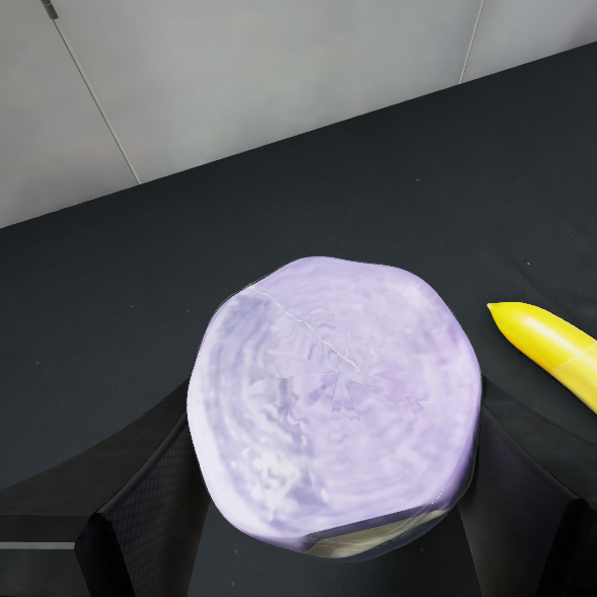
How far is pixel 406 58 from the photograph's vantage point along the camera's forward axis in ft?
1.34

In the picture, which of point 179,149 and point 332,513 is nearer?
point 332,513

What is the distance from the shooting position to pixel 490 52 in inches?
17.59

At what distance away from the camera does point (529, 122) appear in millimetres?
412

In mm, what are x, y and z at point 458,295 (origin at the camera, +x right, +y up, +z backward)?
(128, 3, -301)

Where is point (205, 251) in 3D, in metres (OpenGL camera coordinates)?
(-0.079, 0.041, -0.341)

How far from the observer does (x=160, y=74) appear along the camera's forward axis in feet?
1.07

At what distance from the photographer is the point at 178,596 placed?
3.38 inches

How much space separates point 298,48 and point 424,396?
375mm

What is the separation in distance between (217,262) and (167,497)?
0.883 feet

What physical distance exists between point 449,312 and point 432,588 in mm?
194

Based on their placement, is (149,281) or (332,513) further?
(149,281)

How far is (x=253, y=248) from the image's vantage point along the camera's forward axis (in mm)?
340

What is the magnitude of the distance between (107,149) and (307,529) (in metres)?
0.38

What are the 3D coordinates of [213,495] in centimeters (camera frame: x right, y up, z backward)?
(-1.5, -3.4, -7.2)

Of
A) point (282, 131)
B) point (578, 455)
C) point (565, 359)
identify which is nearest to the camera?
point (578, 455)

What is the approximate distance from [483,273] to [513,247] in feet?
0.14

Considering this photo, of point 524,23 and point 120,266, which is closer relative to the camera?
point 120,266

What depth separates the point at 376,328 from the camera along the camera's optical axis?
8.8 cm

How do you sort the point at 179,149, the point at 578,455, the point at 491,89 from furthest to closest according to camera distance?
the point at 491,89 → the point at 179,149 → the point at 578,455

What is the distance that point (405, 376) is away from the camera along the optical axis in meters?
0.08

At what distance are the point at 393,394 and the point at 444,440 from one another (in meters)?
0.01

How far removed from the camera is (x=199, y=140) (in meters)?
0.39
